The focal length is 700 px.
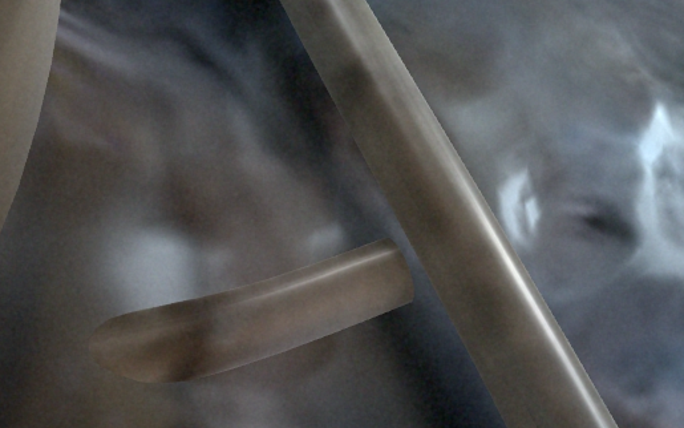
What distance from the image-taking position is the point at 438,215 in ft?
1.027

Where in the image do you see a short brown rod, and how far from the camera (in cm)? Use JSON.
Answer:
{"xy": [349, 277], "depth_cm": 33.2}

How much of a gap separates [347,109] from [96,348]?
0.534ft

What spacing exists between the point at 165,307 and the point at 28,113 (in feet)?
0.550

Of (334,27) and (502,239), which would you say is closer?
(502,239)

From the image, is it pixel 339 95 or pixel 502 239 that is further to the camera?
pixel 339 95

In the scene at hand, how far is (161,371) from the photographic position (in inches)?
11.44

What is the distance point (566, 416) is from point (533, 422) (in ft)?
0.043

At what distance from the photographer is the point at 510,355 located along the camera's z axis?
0.287 m

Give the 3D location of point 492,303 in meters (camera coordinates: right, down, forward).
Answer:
(0.064, 0.038, 0.295)

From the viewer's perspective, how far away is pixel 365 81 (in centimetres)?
34.5

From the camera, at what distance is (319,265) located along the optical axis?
0.338 m

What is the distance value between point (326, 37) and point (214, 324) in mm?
157

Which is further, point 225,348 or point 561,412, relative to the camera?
point 225,348

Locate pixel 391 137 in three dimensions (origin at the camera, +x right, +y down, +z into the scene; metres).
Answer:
(0.023, -0.036, 0.332)

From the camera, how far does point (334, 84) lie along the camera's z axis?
0.358 m

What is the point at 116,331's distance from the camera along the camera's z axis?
285 millimetres

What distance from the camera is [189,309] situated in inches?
12.03
